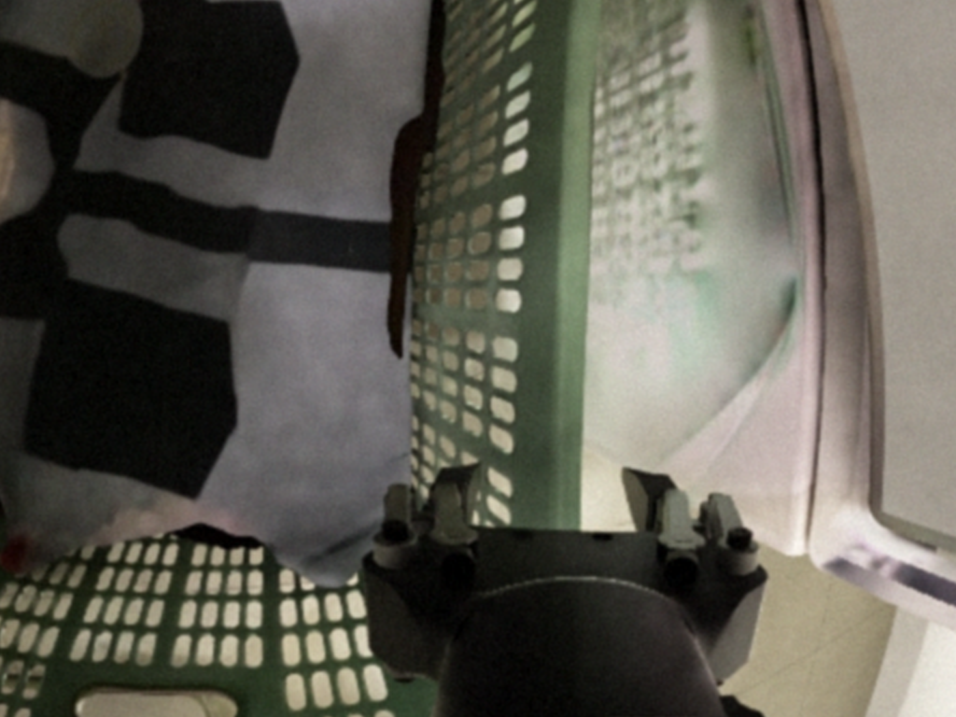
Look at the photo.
(1) From the tips of the fingers, how far forward along the approach axis is the dark brown garment at (416,138)? No need to be exact.
Solution: Approximately 12 centimetres.
(2) From the tips of the fingers, how far forward along the approach axis is the grey striped shirt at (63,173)? No need to be exact.
Solution: Approximately 6 centimetres.
(3) From the tips of the fingers, how far forward along the approach axis is the spot at (278,371)? No need to be exact.
Solution: Approximately 11 centimetres.
